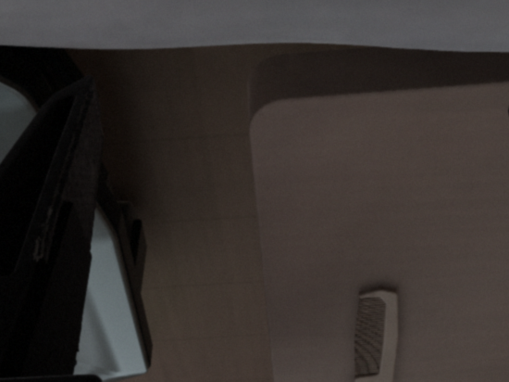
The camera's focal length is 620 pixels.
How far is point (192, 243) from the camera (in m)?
1.116
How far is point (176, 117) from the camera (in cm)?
92.5
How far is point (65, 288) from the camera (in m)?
0.083
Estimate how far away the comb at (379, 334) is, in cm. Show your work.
Real size ≈ 2.6 cm
Edges: (355, 334), (397, 334)
Size in the image = 397 - 355 = 42 px
Depth = focal length * real size / size in the image = 620 * 2.6 / 42 = 38.4 cm
